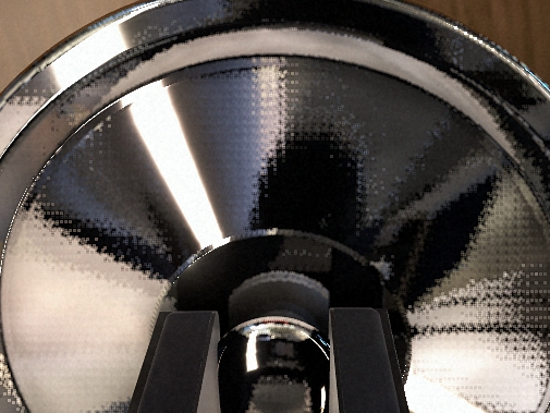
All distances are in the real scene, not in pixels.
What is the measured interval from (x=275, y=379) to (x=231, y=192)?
0.080 feet

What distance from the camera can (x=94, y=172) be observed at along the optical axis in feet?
0.350

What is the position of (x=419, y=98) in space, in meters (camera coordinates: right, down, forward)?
(0.018, -0.013, 0.101)

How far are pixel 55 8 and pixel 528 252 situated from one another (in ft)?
0.387

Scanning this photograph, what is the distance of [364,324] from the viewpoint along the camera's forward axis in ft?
0.324

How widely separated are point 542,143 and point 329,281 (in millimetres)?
32

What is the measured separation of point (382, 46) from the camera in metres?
0.096

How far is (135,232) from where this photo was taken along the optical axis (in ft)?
0.354

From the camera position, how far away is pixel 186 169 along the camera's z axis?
0.105 meters

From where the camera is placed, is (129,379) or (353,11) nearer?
(353,11)

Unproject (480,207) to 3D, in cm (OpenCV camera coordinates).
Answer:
(2.7, 0.0, 10.5)

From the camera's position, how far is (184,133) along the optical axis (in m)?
0.104

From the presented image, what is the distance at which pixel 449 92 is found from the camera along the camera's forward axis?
0.099 meters

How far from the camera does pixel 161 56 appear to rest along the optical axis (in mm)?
99

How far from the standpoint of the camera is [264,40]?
0.098 metres

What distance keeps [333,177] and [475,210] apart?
0.019 metres

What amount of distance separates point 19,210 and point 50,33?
80mm

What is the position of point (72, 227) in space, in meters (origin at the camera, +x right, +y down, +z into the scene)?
(-0.027, 0.003, 0.110)
